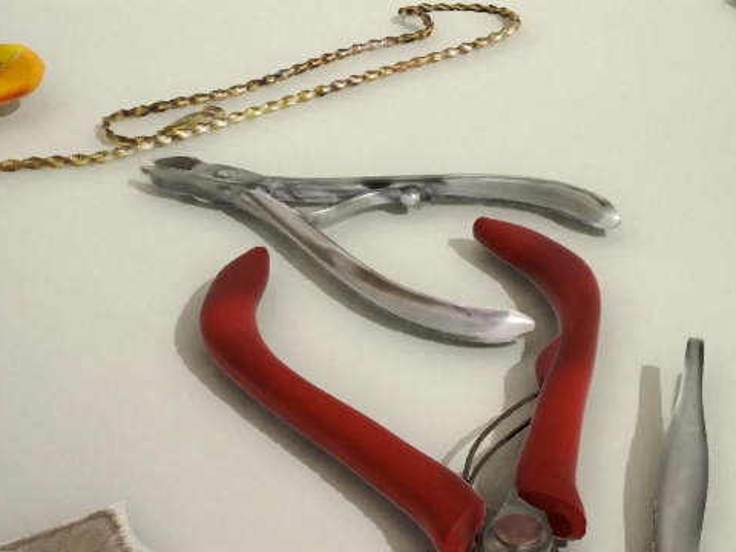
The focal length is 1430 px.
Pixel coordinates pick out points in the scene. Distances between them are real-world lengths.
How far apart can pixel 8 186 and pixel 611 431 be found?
0.528ft

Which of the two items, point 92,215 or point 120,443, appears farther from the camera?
point 92,215

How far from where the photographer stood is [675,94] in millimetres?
378

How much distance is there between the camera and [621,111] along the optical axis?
0.369m

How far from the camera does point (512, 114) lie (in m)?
0.368

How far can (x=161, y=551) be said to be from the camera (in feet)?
0.747

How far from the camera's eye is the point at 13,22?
430 millimetres

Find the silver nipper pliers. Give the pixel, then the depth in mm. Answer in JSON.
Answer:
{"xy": [379, 289], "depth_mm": 283}

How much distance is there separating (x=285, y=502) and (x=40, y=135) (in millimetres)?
159

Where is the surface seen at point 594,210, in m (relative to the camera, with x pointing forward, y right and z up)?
(0.311, 0.049, 0.014)

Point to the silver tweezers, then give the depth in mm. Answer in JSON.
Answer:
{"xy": [689, 423], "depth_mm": 243}

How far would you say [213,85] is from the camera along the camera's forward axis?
1.271ft

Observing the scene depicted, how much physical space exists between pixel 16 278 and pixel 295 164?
7.6 centimetres

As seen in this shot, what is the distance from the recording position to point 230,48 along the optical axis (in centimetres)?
41.0

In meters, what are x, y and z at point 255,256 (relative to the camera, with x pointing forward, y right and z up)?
(0.293, -0.023, 0.004)

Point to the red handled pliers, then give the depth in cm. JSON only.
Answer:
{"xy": [542, 476], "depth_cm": 22.8}

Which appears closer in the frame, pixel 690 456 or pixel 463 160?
pixel 690 456

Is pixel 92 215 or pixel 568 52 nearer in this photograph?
pixel 92 215

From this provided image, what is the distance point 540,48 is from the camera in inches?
16.00

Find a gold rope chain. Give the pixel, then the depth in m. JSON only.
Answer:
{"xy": [186, 131], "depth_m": 0.356}

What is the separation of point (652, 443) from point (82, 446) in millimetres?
100
